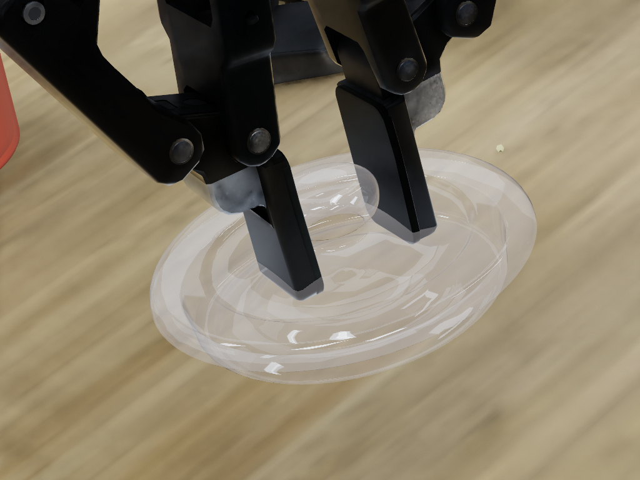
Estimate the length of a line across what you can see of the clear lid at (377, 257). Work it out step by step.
Physical size ≈ 9.1 cm
Endpoints: (152, 317), (536, 216)
Apparent size = sqrt((536 - 152)^2 + (317 - 216)^2) = 397 px
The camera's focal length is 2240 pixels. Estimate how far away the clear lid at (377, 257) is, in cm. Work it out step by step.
Depth = focal length * physical size / apparent size = 2240 * 9.1 / 397 = 51.3 cm
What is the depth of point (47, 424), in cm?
58.2
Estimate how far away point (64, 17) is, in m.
0.452
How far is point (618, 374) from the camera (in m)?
0.540
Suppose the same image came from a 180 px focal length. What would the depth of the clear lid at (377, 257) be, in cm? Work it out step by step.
Depth = focal length * physical size / apparent size = 180 * 9.1 / 397 = 4.1 cm
